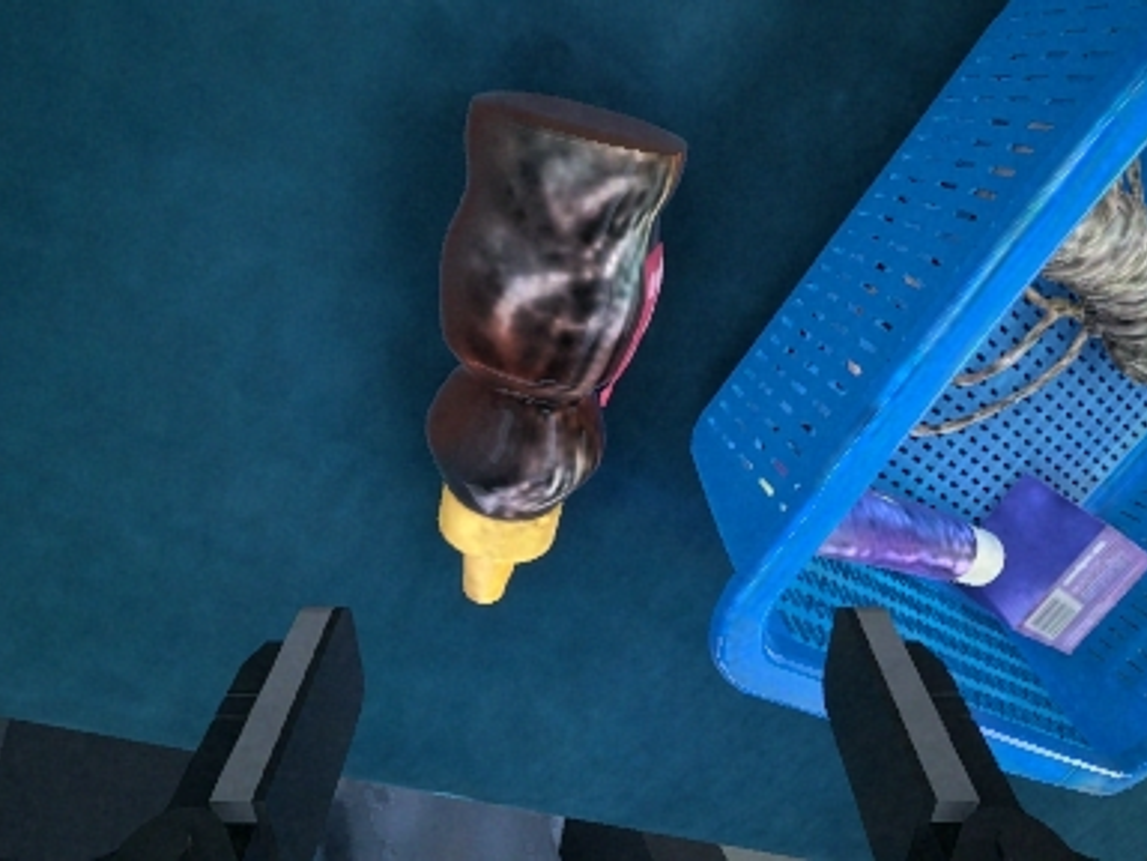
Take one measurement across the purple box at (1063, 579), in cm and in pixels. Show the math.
Physical span ≈ 7.9 cm
Opposite edges: (983, 520), (1107, 611)
Apparent span = √((1107 − 983)² + (611 − 520)²) = 154 px
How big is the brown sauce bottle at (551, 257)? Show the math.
Physical span ≈ 11.4 cm
Opposite edges: (498, 519), (583, 104)
Apparent span = √((583 − 498)² + (519 − 104)²) = 424 px
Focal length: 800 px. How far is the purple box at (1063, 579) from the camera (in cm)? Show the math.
Depth = focal length × physical span ÷ apparent span = 800 × 7.9 ÷ 154 = 41.0 cm
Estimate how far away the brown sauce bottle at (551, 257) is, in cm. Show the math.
Depth = focal length × physical span ÷ apparent span = 800 × 11.4 ÷ 424 = 21.5 cm
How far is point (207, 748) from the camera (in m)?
0.107
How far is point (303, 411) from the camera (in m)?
0.255
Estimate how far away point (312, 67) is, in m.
0.210
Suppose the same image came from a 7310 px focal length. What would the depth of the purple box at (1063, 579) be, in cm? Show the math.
Depth = focal length × physical span ÷ apparent span = 7310 × 7.9 ÷ 154 = 375.0 cm
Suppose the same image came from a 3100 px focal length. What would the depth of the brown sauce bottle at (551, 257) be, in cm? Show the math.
Depth = focal length × physical span ÷ apparent span = 3100 × 11.4 ÷ 424 = 83.3 cm
